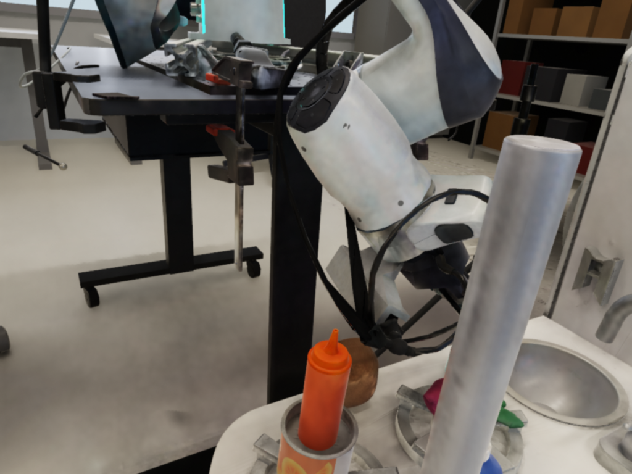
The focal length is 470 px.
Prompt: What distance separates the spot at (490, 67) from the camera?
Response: 41.5 cm

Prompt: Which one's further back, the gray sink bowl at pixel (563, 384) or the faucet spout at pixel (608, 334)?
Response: The gray sink bowl

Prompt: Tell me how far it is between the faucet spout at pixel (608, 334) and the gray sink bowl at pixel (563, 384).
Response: 16.5 cm

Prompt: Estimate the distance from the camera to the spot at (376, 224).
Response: 43.6 cm

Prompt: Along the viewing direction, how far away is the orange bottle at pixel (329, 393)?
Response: 36.1 cm

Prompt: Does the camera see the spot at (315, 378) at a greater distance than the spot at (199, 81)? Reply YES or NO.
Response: NO

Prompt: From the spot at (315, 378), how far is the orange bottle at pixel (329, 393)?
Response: 1.6 cm

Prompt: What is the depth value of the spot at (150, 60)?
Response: 90.0 cm

